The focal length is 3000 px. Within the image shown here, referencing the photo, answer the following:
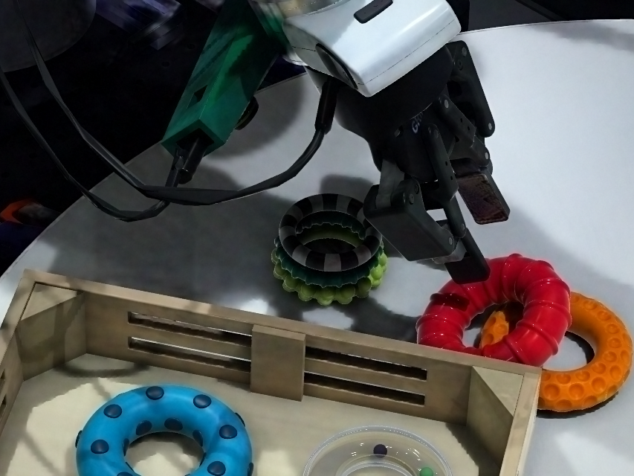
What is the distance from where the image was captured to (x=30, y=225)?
74.59 inches

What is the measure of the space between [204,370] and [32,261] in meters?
0.140

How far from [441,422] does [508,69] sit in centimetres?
31.2

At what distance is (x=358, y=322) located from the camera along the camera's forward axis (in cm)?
175.9

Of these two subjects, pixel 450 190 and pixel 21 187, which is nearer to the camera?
pixel 450 190

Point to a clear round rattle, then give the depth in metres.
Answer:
[377, 440], 1.661 metres

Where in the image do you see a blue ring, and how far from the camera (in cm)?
(213, 436), 165.5 cm

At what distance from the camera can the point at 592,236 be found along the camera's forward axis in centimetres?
181.7

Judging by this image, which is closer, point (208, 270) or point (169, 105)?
point (208, 270)

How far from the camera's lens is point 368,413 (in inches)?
67.09

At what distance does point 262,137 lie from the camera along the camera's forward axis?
187.0cm

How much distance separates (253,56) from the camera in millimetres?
1634

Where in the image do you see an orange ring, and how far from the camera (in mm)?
(589,381), 1701 mm

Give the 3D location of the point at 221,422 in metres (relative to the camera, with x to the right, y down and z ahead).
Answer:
(-0.053, 0.102, 1.659)

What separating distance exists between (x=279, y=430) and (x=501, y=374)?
13.2 centimetres

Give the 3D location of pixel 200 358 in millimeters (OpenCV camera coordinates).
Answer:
(-67, 69, 1716)

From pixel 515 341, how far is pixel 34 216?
385 mm

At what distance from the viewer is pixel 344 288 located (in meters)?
1.760

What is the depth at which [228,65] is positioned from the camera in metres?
1.635
